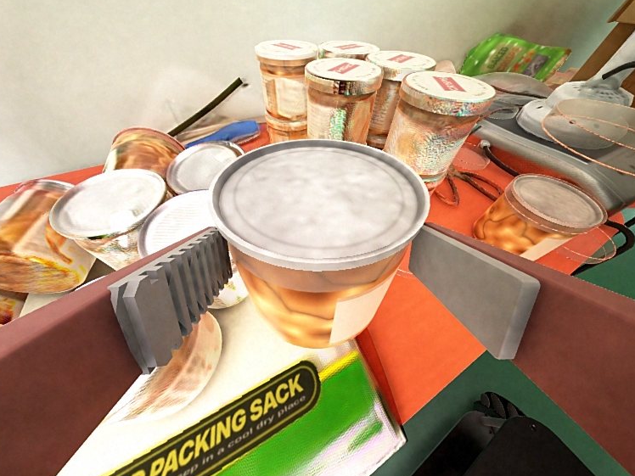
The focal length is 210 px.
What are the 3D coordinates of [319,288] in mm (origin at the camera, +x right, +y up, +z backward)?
(0, -16, -65)

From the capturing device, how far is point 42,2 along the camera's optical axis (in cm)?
24.9

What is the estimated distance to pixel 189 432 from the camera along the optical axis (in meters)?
0.148

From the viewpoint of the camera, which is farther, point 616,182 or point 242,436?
point 616,182

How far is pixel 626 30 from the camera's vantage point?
434 millimetres

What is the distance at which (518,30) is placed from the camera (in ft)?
2.226

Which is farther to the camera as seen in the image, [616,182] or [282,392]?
[616,182]

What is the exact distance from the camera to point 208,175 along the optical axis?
20.8cm

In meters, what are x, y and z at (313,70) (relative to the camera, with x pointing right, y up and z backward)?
(-0.005, 0.178, -0.216)

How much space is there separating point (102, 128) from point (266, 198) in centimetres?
49.5

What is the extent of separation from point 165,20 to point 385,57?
341mm

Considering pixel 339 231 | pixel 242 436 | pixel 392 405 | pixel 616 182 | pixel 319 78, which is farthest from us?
pixel 616 182

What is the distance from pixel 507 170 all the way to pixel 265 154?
0.486 m

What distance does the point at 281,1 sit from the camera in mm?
356

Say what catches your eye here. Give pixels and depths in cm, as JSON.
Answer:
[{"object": "green snack bag", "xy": [512, 48], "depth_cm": 59.0}, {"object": "clear lid", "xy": [605, 131], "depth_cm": 12.8}]

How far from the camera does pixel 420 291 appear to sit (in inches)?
9.80

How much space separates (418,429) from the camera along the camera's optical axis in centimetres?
72.4

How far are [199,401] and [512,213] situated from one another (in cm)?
36.6
